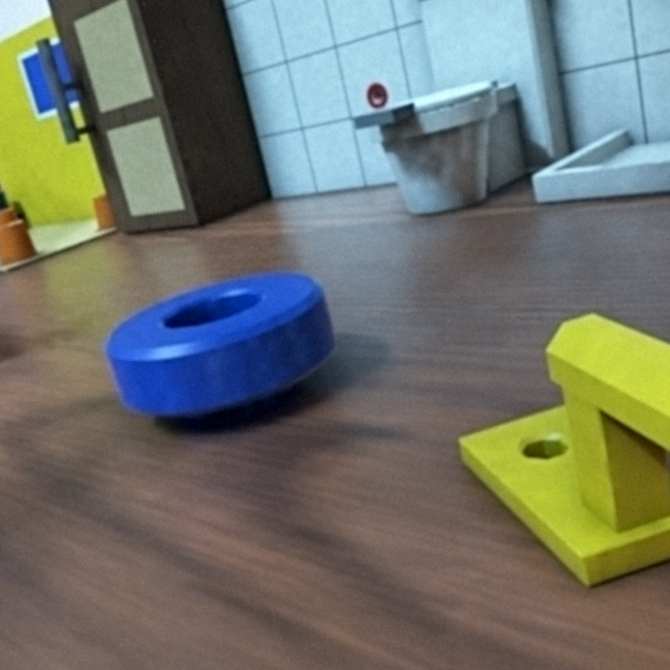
By how much does the camera's distance to the orange tapered cylinder located at (14, 240) exceed its distance to the grab rail located at (617, 471)? -> 45.2cm
Am I right that the point at (69, 623) is closer to the camera than the thick blue ring located at (193, 366), or not? Write 1 for yes and 0 for no. -> 1
Camera-wise, the point at (393, 149) or the point at (215, 176), which is closer? -> the point at (393, 149)
When you look at this picture and think about how far things are from the camera, which would you say is nearer, the point at (277, 166) or the point at (642, 652)? -> the point at (642, 652)
Report the depth value at the point at (556, 353). -> 11.2cm
